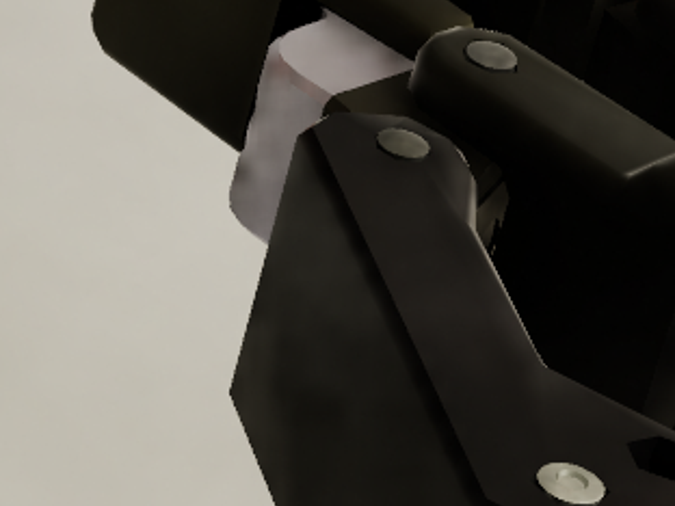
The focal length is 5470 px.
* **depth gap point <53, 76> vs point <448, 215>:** 14.9 in
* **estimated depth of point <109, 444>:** 30.5 in
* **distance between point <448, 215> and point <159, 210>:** 14.6 in
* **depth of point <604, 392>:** 17.7 in
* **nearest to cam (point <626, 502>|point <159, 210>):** Point <626, 502>
